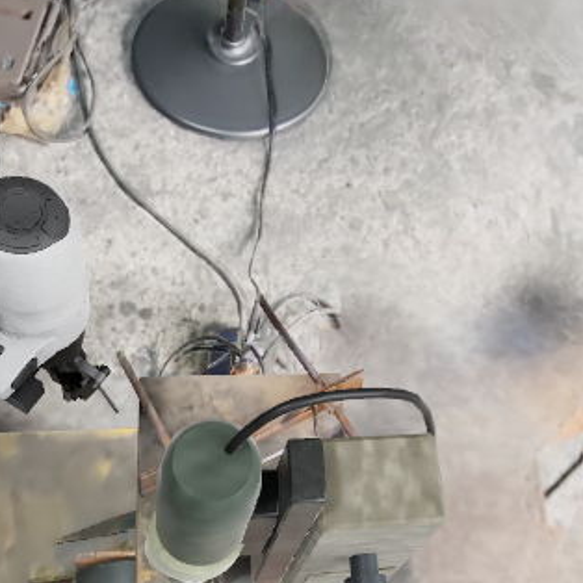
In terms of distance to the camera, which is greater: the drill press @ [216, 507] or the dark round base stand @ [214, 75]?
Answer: the dark round base stand
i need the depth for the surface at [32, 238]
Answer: approximately 2.5 ft
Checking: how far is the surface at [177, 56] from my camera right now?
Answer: approximately 7.1 ft
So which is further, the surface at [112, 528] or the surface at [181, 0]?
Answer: the surface at [181, 0]
